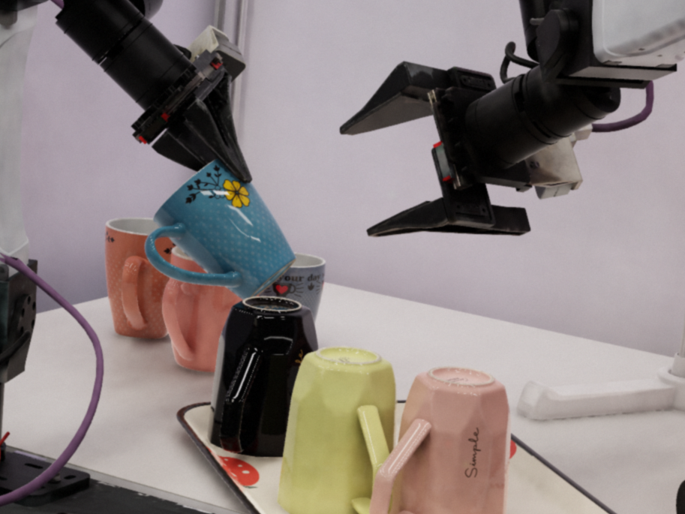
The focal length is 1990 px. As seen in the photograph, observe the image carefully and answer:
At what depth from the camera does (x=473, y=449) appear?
53.80 inches

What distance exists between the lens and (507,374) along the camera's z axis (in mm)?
1871

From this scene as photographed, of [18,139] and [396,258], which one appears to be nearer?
[18,139]

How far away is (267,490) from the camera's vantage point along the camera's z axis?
1466mm

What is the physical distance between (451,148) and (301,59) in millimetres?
753

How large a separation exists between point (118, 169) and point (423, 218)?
0.69 metres

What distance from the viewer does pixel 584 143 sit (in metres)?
2.05

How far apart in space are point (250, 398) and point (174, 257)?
272 mm

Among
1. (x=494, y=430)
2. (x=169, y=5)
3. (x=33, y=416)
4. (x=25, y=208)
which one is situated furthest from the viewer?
(x=169, y=5)

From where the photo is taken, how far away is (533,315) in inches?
82.76

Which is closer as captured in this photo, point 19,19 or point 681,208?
point 19,19

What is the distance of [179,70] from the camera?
5.428 feet

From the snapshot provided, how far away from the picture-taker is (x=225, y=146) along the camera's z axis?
1637 mm

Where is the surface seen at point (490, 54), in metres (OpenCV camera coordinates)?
(0.155, -0.213, 2.086)

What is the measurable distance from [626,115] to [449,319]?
28.0 centimetres

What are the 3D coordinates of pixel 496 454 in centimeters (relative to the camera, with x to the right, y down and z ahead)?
(10.7, 13.7, 137.6)

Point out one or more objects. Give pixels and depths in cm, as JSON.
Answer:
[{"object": "strawberry tray", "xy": [545, 491], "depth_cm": 151.0}, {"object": "light pink mug", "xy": [435, 446], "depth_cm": 136.6}, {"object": "blue mug", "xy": [216, 232], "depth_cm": 162.9}, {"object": "yellow green mug", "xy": [348, 413], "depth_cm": 138.9}]

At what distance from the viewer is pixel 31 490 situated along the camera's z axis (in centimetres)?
131.9
